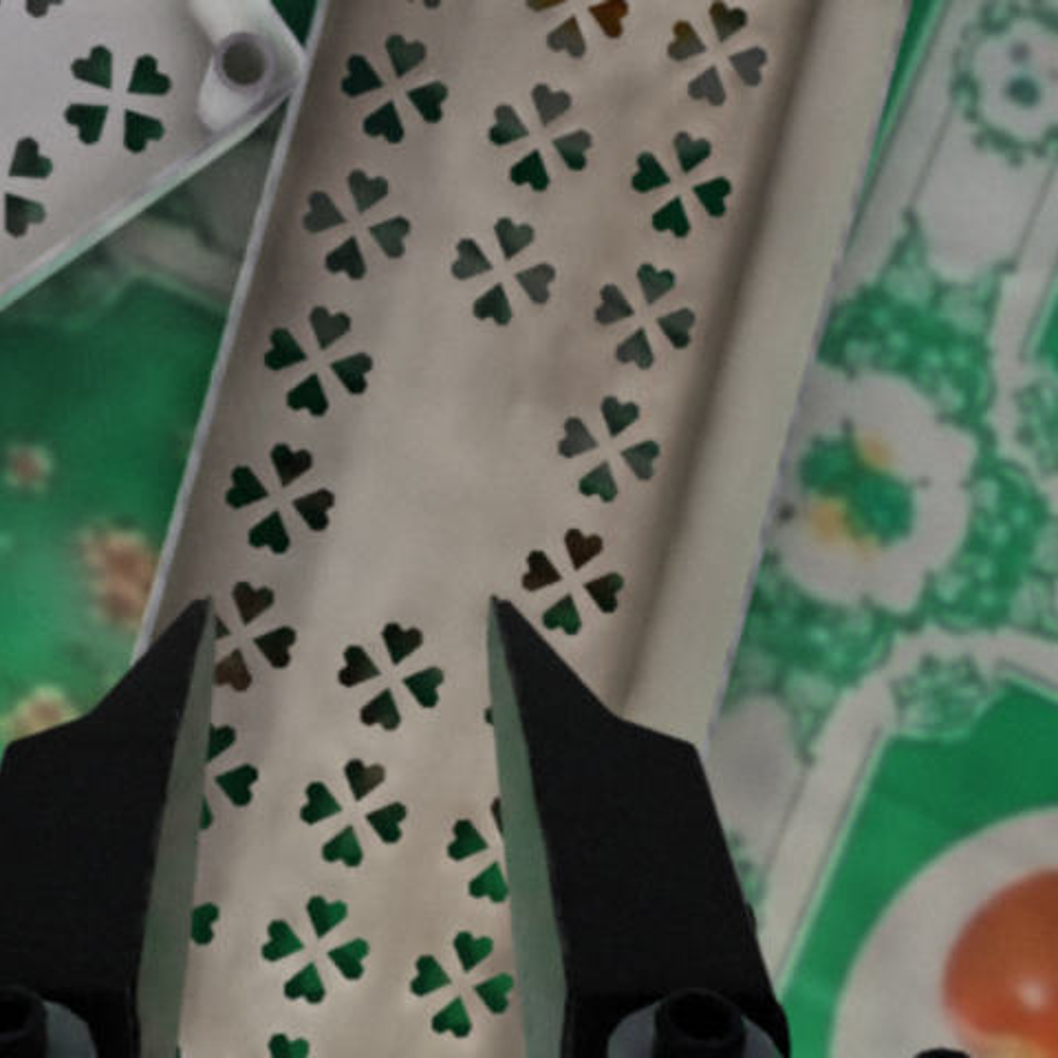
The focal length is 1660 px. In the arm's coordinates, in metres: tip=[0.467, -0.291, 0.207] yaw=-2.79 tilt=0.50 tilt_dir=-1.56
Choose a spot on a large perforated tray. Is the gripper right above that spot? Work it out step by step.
Large perforated tray: pixel (16, 54)
Where the gripper would land: (208, 559)
Gap right in the picture ≈ -0.034 m
Gap up in the picture ≈ 0.090 m
Picture right, in the arm's axes = (cos(yaw), sin(yaw)) = (cos(-2.79), sin(-2.79)) = (-0.939, -0.344)
Picture up, in the arm's axes = (-sin(yaw), cos(yaw)) = (0.344, -0.939)
Move = gap right × picture right + gap up × picture up = -0.034 × (-0.939, -0.344) + 0.090 × (0.344, -0.939) = (0.063, -0.073) m
Target = tip + move = (0.467, -0.291) + (0.063, -0.073) = (0.530, -0.364) m
Distance to move = √(0.063² + (-0.073)²) = 0.096 m
Lined up (within 0.02 m)? 0.096 ≥ 0.02, so no
